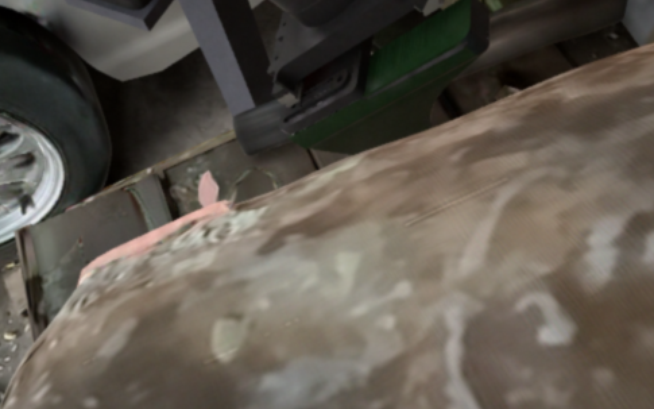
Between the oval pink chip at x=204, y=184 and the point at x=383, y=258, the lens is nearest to the point at x=383, y=258.
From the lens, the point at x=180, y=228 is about 8 inches away.
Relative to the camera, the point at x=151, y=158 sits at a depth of 55 inches.
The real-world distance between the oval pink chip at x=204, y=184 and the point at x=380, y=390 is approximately 12 inches.
